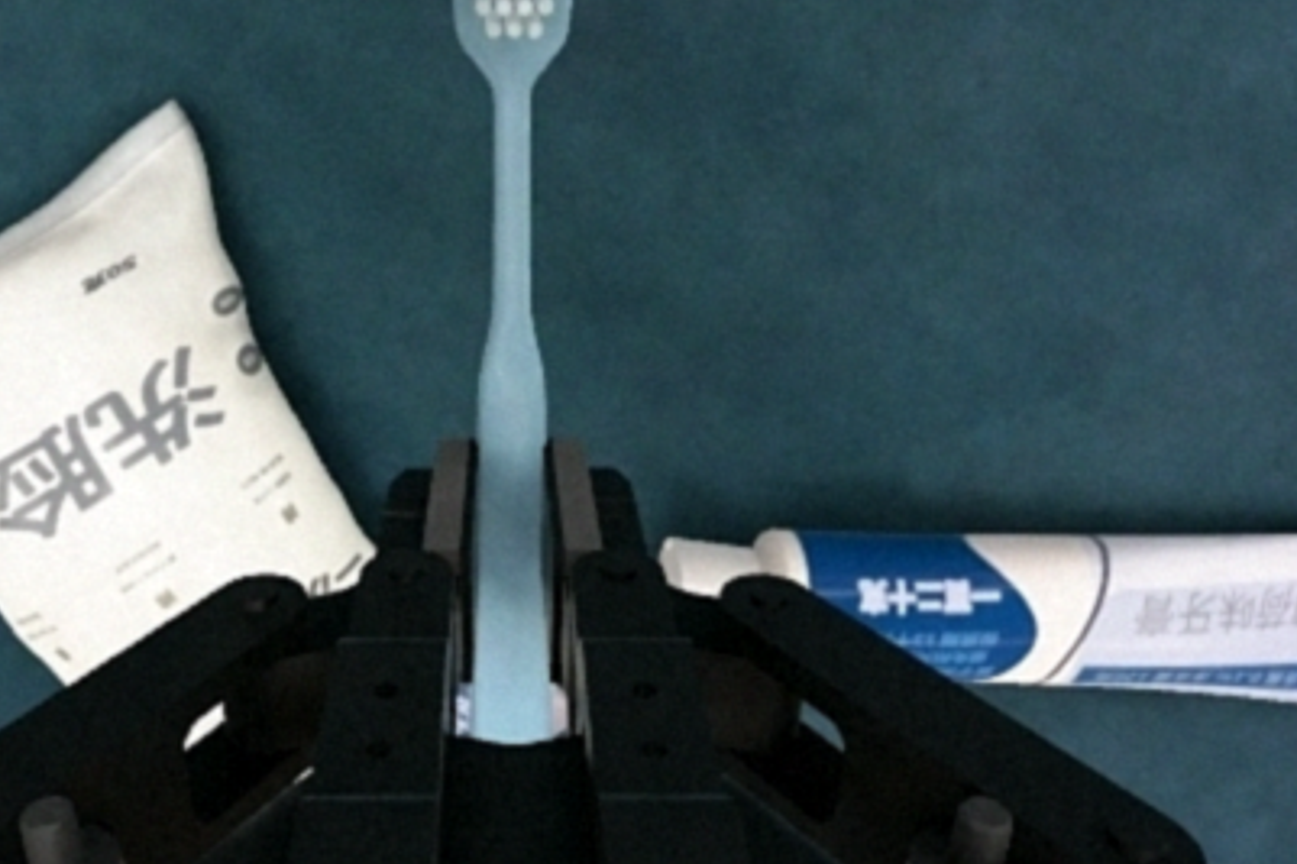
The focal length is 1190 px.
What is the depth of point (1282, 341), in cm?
29.9
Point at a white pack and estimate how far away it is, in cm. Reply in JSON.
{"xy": [66, 493], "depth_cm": 27.9}
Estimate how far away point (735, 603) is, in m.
0.146
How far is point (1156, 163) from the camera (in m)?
0.286
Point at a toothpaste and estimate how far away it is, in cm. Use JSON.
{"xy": [1136, 635], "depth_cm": 29.9}
